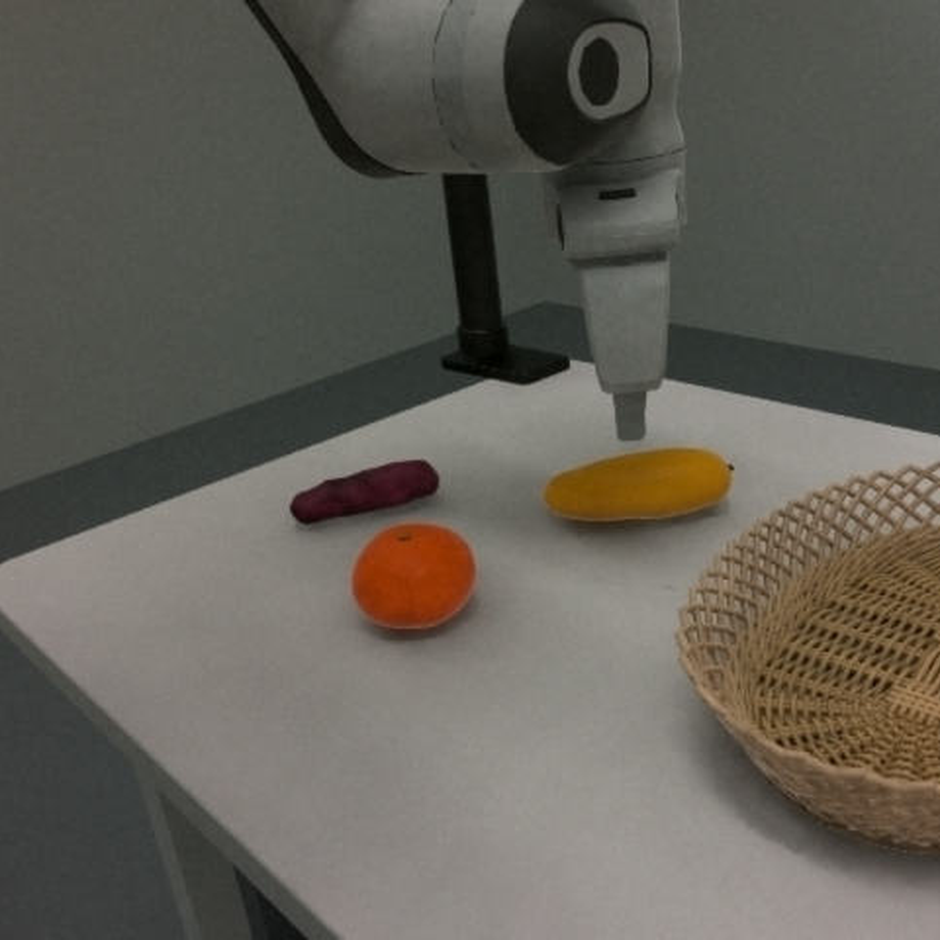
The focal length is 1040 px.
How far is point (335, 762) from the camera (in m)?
0.52
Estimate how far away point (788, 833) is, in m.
0.45
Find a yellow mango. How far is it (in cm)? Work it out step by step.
Position in the image: (633, 474)
Edges: (544, 501), (730, 472)
Size in the image = √((730 - 544)² + (501 - 472)²) = 188 px
True size ≈ 12.8 cm
Distance = focal length × true size / size in the image = 1040 × 12.8 / 188 = 70.8 cm
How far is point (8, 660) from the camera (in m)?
2.08
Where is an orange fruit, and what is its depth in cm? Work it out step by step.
Position in the image: (418, 561)
Edges: (352, 575), (475, 575)
Size in the image = 475 - 352 = 123 px
True size ≈ 7.2 cm
Distance = focal length × true size / size in the image = 1040 × 7.2 / 123 = 60.9 cm
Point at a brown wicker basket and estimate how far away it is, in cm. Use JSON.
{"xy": [888, 809], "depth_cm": 41.3}
